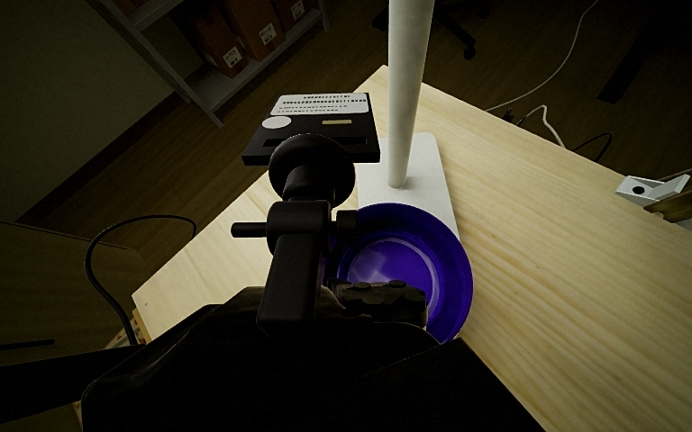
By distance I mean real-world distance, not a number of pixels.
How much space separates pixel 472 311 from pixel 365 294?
16.0cm

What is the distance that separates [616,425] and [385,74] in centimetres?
36.1

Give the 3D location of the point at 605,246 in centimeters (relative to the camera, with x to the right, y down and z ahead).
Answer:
(20.2, 2.4, 17.3)

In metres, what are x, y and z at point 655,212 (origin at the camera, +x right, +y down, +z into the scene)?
(0.245, -0.002, 0.176)

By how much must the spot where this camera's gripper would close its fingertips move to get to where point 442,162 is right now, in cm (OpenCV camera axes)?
(10.2, -9.4, 8.6)

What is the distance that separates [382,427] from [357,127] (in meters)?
0.065

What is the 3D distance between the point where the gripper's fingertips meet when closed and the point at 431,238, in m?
0.073

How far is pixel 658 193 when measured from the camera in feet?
0.559

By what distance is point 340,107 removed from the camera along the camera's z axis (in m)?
0.077

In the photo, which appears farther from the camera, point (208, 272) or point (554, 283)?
point (208, 272)

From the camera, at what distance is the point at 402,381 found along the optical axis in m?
0.028

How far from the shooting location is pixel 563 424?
0.462ft

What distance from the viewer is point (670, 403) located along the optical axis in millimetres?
137

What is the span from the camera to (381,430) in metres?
0.023

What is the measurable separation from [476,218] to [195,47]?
1.787 metres

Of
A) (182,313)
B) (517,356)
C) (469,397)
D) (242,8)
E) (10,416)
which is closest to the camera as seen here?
(469,397)

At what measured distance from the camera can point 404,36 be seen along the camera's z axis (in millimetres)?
89

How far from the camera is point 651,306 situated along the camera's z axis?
15.5 cm

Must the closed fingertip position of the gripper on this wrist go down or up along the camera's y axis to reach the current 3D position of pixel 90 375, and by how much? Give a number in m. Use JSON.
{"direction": "down", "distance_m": 0.083}

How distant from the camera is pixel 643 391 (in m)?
0.140

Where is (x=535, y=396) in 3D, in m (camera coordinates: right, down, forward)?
(0.126, 0.120, 0.148)

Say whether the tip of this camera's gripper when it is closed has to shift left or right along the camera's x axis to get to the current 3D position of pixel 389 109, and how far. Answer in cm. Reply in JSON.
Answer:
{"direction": "right", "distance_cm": 3.0}

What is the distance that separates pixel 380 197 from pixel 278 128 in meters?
0.147

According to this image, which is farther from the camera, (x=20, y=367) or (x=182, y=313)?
(x=182, y=313)

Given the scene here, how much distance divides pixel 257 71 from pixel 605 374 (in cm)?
171.2

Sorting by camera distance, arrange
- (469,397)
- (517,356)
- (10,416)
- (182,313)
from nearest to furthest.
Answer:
(469,397) < (517,356) < (182,313) < (10,416)

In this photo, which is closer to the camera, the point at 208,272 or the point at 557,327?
the point at 557,327
